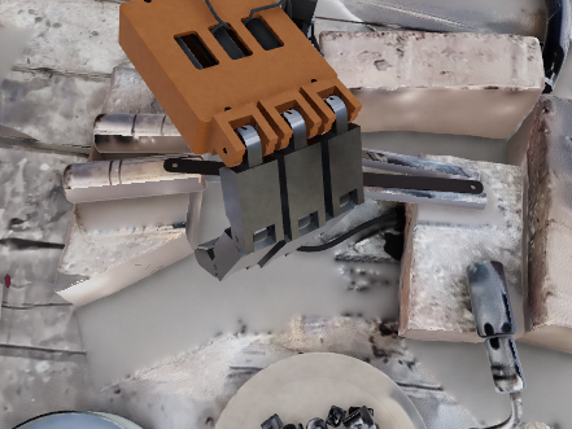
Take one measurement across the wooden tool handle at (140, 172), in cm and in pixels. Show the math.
Physical size ≈ 3.6 cm
Opposite edges: (139, 158), (142, 196)
Size in the image = √((142 - 139)² + (196 - 158)²) = 38 px
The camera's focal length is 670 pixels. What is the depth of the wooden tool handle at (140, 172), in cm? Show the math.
Depth = focal length · physical size / size in the image = 670 · 3.6 / 38 = 63.5 cm
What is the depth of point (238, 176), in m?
0.43
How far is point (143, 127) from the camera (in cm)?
61.9
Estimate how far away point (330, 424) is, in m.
0.63
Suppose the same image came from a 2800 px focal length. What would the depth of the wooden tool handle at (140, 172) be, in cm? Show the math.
Depth = focal length · physical size / size in the image = 2800 · 3.6 / 38 = 265.3 cm
